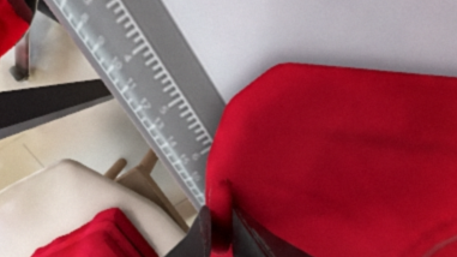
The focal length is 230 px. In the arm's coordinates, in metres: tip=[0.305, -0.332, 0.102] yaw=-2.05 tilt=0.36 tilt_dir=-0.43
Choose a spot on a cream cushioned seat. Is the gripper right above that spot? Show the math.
Cream cushioned seat: at (43, 192)
Going straight down, the gripper lands at: (218, 186)
Offset right in the picture ≈ -0.298 m
Offset up in the picture ≈ -0.165 m
Picture right, in the arm's axes = (cos(yaw), sin(yaw)) = (cos(-2.05), sin(-2.05)) = (-0.461, -0.887)
Picture up, in the arm's axes = (-sin(yaw), cos(yaw)) = (0.887, -0.461)
Move = offset right × picture right + offset up × picture up = -0.298 × (-0.461, -0.887) + (-0.165) × (0.887, -0.461) = (-0.009, 0.340) m
Target = tip + move = (0.305, -0.332) + (-0.009, 0.340) = (0.296, 0.008) m
Length of the move = √((-0.009)² + 0.340²) = 0.340 m
Lined up (within 0.02 m)? 0.340 ≥ 0.02, so no
